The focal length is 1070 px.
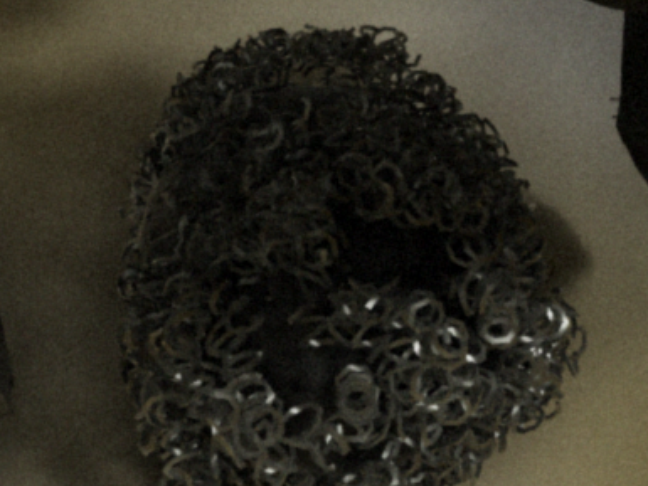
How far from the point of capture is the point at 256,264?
11.7cm

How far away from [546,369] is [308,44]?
57 mm

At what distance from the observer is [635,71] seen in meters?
0.145

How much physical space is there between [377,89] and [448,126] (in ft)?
0.037

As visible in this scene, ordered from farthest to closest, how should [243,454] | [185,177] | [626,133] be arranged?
[626,133] → [185,177] → [243,454]

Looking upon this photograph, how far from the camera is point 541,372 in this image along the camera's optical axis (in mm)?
121

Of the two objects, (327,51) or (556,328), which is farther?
(327,51)

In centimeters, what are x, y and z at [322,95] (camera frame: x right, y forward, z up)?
(0.0, 14.2, 2.0)

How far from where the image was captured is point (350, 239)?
122 millimetres

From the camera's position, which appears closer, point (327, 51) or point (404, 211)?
point (404, 211)

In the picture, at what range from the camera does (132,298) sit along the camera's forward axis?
123 millimetres

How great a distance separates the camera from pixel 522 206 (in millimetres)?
131

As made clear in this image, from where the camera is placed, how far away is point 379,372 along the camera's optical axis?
117mm

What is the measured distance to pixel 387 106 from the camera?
5.41 inches

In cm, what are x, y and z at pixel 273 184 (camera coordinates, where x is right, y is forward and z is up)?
(-0.6, 12.2, 0.7)

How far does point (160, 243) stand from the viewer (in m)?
0.125

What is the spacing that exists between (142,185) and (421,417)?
2.23 inches

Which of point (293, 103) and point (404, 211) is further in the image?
point (293, 103)

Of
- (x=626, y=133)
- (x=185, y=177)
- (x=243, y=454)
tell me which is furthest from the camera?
(x=626, y=133)

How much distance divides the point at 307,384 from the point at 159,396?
0.016 m

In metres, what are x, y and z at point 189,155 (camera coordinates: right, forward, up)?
(-0.017, 0.135, 0.011)

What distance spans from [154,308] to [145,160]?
0.106ft
